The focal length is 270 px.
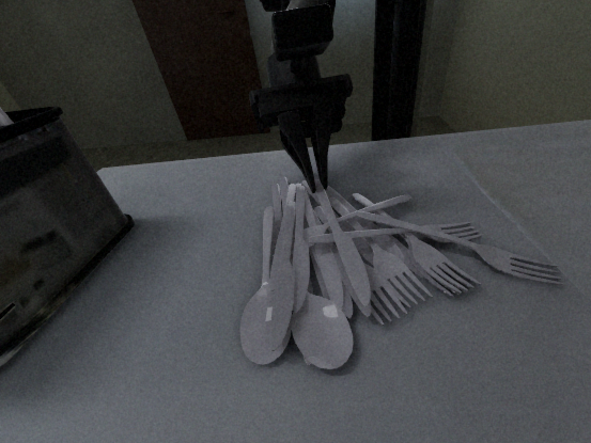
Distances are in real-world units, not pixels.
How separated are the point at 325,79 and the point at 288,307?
213 millimetres

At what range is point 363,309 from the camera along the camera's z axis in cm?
18.1

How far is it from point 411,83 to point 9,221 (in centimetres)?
69.0

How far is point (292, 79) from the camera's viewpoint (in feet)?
0.867

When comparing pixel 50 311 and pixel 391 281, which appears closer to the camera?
pixel 391 281

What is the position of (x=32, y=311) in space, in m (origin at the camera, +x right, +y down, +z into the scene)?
(-0.206, 0.071, 0.220)

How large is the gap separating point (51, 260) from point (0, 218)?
1.93 inches

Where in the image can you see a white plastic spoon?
[313,330]

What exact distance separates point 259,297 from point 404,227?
0.131m

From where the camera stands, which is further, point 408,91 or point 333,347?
point 408,91

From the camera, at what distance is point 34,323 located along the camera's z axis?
215 mm

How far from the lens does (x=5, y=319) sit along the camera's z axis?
203 millimetres

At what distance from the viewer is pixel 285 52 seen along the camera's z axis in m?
0.201

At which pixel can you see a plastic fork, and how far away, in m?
(496, 258), 0.201 m

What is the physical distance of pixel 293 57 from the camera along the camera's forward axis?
217mm

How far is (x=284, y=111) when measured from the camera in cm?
25.5

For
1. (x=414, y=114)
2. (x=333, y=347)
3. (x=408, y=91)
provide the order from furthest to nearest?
(x=414, y=114), (x=408, y=91), (x=333, y=347)

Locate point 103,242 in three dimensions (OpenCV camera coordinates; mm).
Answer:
(-196, 22, 283)

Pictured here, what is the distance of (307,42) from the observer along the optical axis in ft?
0.619
